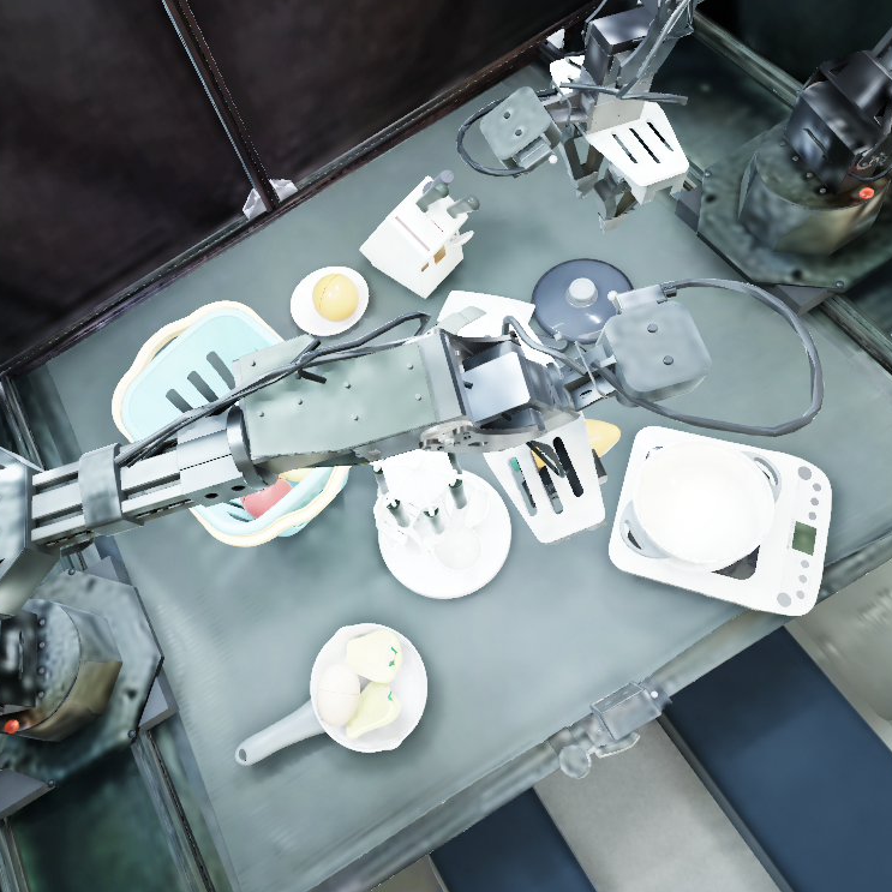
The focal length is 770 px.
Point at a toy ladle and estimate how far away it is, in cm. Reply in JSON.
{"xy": [464, 550], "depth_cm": 77.6}
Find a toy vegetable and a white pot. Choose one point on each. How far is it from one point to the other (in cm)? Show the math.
Toy vegetable: at (382, 657), depth ~ 75.3 cm
White pot: at (704, 482), depth ~ 74.5 cm
Difference across the image ~ 35.5 cm
Depth difference = 75.3 - 74.5 = 0.8 cm
Distance = sqrt(difference across the image**2 + depth difference**2) = sqrt(35.5**2 + 0.8**2) = 35.5 cm
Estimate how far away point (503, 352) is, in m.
0.412
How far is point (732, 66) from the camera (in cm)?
99.2
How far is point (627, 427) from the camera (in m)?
0.825
